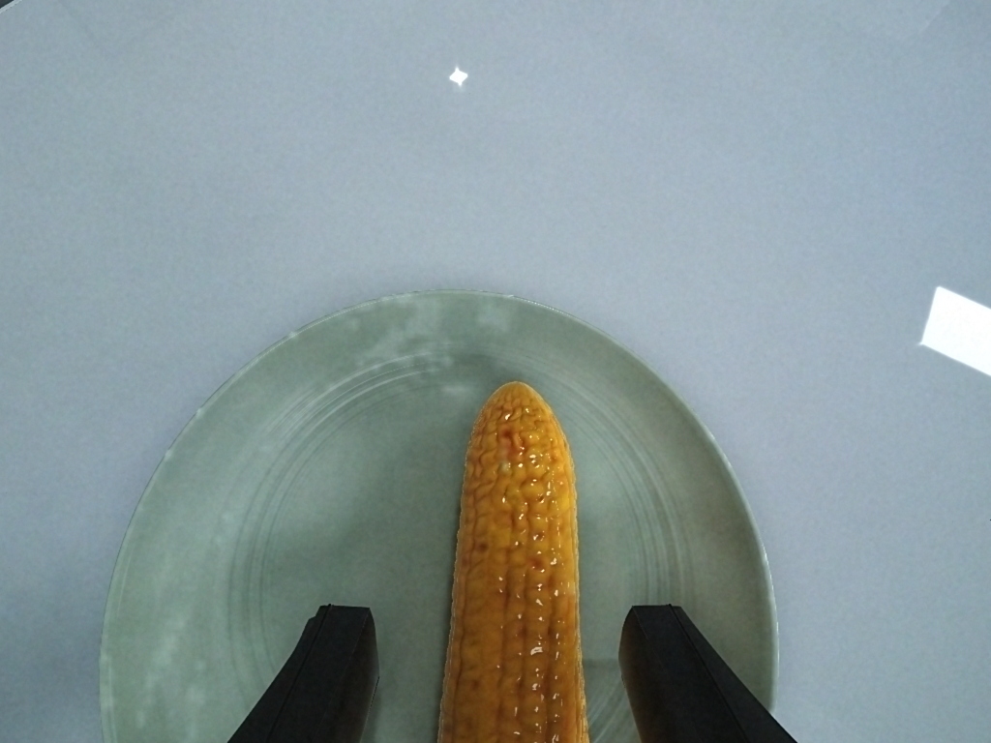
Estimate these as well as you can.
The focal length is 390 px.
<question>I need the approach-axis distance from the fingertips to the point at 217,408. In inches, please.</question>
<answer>1.9 inches</answer>
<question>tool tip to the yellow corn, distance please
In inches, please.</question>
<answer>1.3 inches</answer>
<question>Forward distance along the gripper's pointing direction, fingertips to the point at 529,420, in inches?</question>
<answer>1.3 inches</answer>
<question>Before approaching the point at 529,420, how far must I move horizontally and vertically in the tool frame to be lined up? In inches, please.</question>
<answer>right: 0.4 inches / up: 1.8 inches</answer>
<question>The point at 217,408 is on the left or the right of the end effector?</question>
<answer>left</answer>
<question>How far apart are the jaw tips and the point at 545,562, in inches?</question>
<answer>0.9 inches</answer>
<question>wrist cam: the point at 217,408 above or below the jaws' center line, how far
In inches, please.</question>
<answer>up: 1.7 inches</answer>
